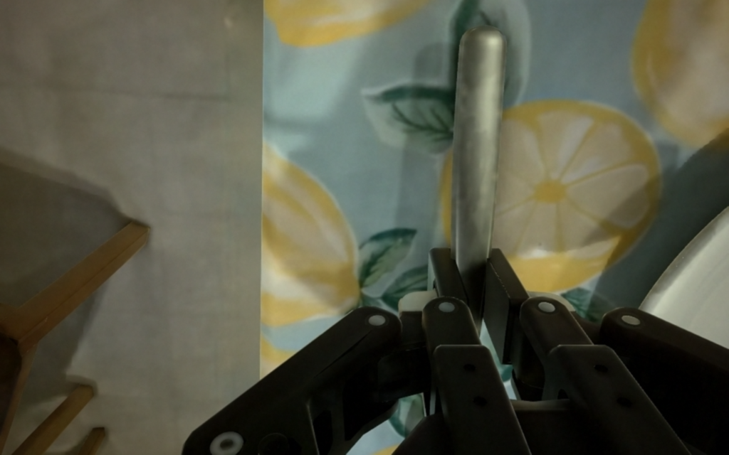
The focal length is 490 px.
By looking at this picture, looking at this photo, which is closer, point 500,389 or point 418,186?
point 500,389

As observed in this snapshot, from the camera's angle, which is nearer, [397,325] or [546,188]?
[397,325]

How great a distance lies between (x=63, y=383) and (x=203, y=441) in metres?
1.253

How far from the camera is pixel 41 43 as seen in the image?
33.57 inches

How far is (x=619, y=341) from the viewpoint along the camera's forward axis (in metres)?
0.116

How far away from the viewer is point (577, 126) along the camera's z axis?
0.168 meters

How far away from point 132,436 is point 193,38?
3.007 feet

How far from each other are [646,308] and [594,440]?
0.091 m

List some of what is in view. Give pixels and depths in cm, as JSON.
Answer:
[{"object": "chair", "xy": [13, 350], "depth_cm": 59.2}]

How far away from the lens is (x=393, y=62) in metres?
0.161

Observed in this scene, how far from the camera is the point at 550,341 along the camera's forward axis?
0.110 metres

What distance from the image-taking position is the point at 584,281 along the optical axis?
0.620 feet

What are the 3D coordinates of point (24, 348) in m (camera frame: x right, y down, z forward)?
(-0.437, 0.155, 0.626)

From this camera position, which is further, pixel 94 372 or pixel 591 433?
pixel 94 372

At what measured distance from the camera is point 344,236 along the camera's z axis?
0.596 ft

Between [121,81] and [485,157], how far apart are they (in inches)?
35.40

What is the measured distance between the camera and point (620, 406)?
3.36 inches

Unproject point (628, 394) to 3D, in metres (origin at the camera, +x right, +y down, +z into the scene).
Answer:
(0.048, 0.030, 0.088)
